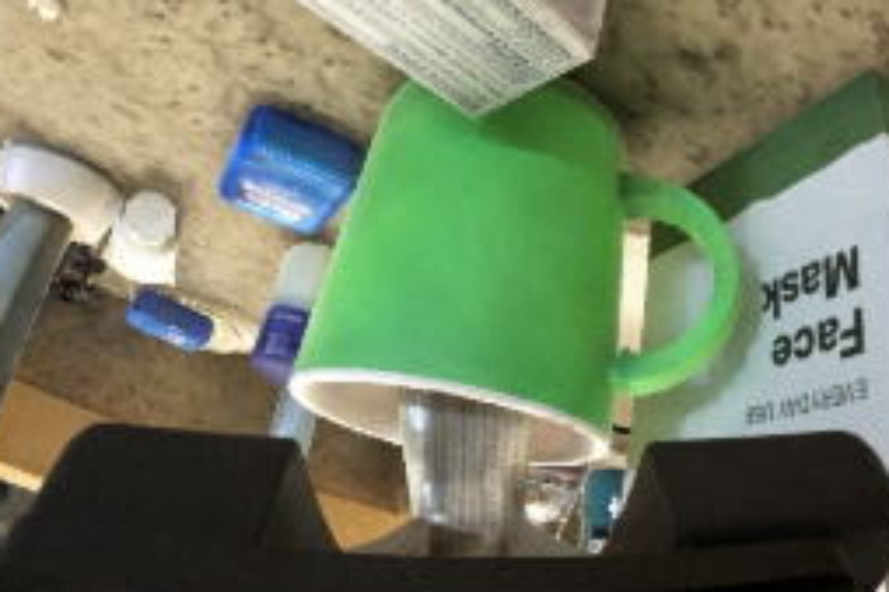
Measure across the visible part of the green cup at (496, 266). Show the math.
Physical size: about 8.9 cm
Edges: (346, 215), (723, 345)
Size in pixels = sqrt((723 - 346)^2 + (345 - 215)^2) = 399 px
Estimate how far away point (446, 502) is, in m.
0.146
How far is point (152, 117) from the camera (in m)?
0.229
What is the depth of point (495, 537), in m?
0.144
